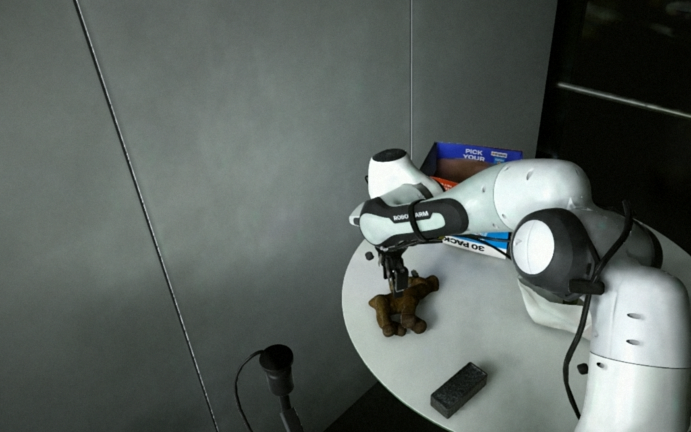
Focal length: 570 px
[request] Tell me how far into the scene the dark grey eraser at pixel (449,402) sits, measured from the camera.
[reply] Around 1.12m.
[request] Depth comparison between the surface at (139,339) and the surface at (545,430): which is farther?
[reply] The surface at (139,339).
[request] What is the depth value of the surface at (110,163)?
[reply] Around 1.23m.
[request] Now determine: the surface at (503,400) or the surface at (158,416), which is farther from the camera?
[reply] The surface at (158,416).
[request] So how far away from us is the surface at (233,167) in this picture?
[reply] Around 1.48m.
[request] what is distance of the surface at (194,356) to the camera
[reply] Around 1.63m.
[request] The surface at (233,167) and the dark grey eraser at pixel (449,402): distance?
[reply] Around 0.79m.
